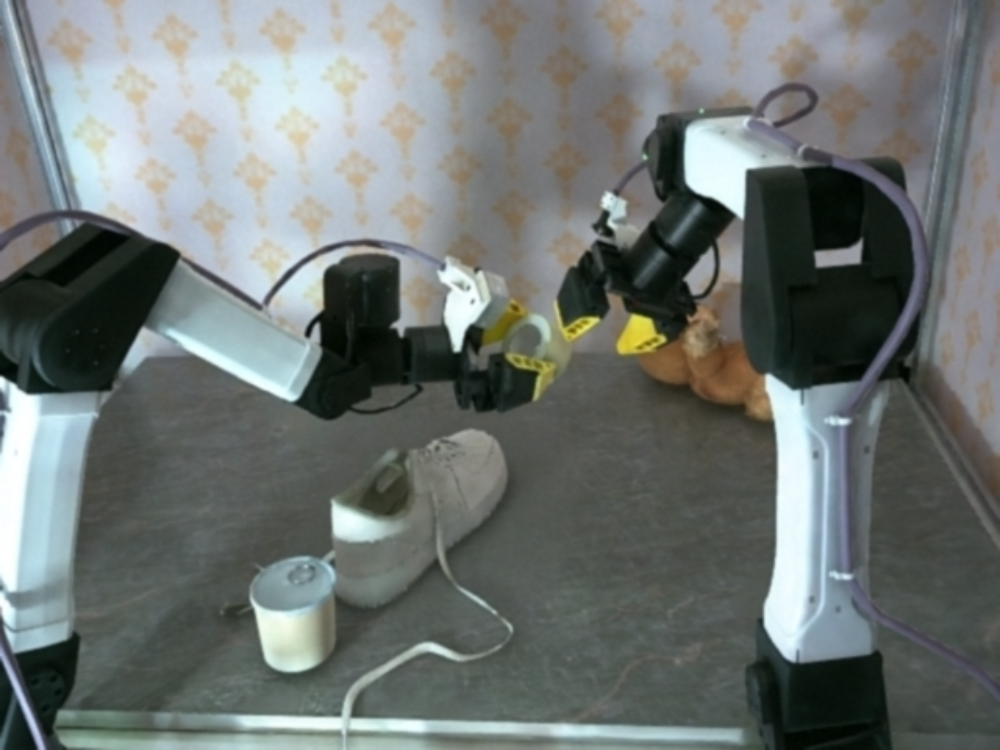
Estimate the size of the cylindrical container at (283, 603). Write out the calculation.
True span ≈ 10.0 cm
Opposite edges: (292, 558), (292, 671)
Span in pixels = 671 - 558 = 113 px
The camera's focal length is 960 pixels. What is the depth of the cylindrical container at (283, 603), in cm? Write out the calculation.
Distance from the camera = focal length · true span / span in pixels = 960 · 10.0 / 113 = 85.0 cm
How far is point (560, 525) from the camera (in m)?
1.046
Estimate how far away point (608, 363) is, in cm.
137.9
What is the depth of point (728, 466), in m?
1.130
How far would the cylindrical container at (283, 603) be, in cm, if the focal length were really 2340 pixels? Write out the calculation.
Distance from the camera = focal length · true span / span in pixels = 2340 · 10.0 / 113 = 207.1 cm
